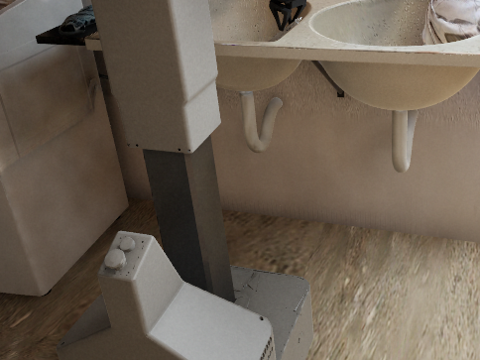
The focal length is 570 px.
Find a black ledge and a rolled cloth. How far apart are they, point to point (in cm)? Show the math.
Black ledge: at (59, 39), depth ≈ 154.2 cm
Rolled cloth: at (69, 26), depth ≈ 153.2 cm
Gap in the image plane ≈ 4.7 cm
Depth gap = 154.2 - 153.2 = 1.0 cm
Straight-line distance = √(gap in the image plane² + depth gap²) = √(4.7² + 1.0²) = 4.8 cm
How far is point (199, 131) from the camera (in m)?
1.261
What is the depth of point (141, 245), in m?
1.172
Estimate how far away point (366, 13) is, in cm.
177.3
